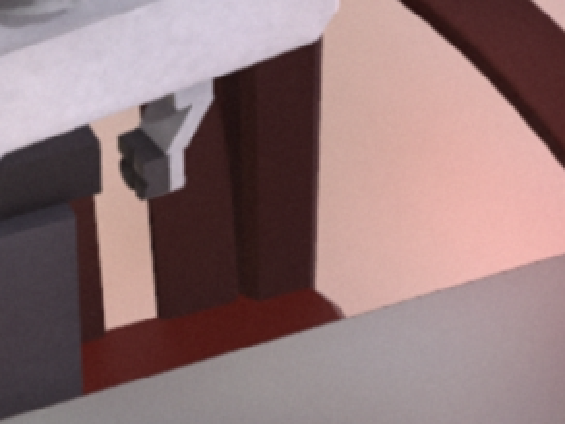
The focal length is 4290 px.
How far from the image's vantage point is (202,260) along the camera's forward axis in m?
2.178

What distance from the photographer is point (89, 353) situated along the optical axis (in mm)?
2168

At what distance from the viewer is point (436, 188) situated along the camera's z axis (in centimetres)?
288.6

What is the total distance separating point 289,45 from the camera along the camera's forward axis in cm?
136.2

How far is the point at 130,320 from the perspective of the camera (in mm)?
2783

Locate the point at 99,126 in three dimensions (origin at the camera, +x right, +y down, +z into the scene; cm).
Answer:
(-12.5, -5.8, 293.6)

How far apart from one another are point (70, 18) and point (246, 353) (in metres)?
0.378

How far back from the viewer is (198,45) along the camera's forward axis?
52.79 inches

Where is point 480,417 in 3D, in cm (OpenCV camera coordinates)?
(7.6, 7.8, 164.0)

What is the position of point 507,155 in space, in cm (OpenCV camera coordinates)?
(15.3, -3.8, 291.2)

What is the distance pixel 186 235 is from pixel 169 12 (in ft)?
2.763

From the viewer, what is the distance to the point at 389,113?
9.670 ft

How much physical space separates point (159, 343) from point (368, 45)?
0.860 metres

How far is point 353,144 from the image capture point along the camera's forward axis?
2922mm

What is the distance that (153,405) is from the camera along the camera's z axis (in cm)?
164.5
